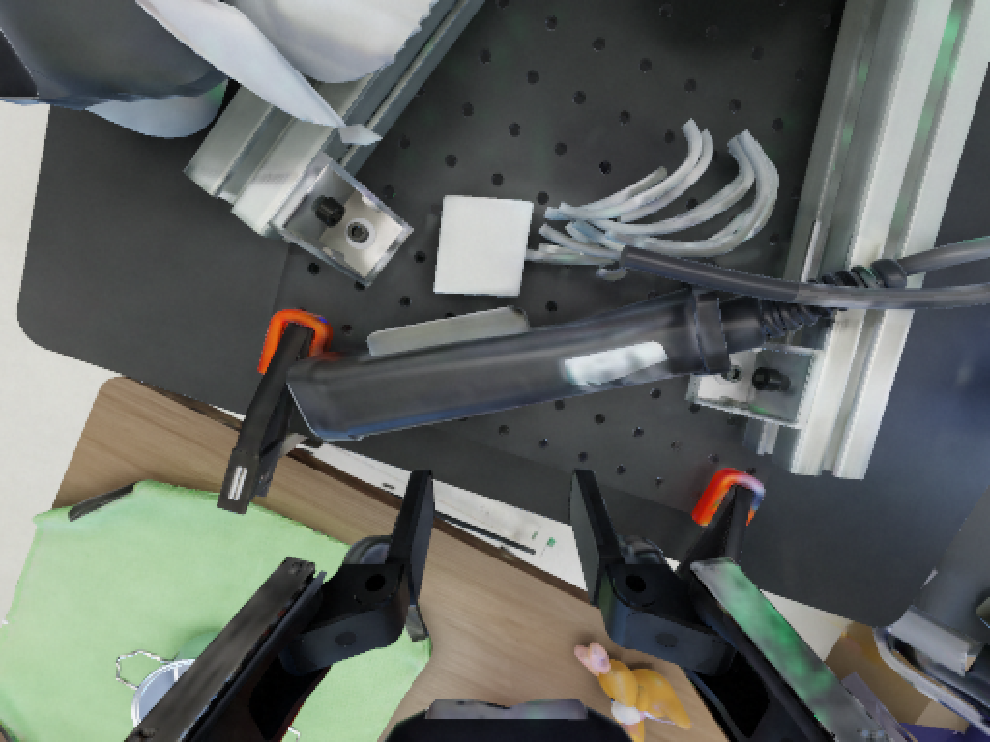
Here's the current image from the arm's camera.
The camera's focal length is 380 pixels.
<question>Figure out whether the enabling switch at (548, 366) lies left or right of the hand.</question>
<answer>right</answer>
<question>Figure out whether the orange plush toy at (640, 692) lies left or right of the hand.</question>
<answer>right</answer>
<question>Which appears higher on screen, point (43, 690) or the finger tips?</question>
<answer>the finger tips</answer>
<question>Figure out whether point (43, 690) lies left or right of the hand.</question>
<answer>left</answer>
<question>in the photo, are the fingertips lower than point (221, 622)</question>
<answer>no</answer>
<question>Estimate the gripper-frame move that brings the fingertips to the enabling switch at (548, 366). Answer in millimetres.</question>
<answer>right by 21 mm, up by 33 mm, forward by 39 mm</answer>
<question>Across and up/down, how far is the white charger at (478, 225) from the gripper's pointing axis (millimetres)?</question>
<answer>left by 10 mm, up by 87 mm</answer>
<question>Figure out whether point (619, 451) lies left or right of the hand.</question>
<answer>right</answer>
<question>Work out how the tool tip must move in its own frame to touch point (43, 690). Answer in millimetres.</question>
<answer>left by 354 mm, down by 251 mm, forward by 53 mm</answer>
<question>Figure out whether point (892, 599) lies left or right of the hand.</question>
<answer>right</answer>
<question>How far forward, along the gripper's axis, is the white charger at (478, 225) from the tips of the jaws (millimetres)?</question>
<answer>82 mm</answer>
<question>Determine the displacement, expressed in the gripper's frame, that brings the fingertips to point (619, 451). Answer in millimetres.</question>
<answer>right by 73 mm, down by 40 mm, forward by 75 mm</answer>
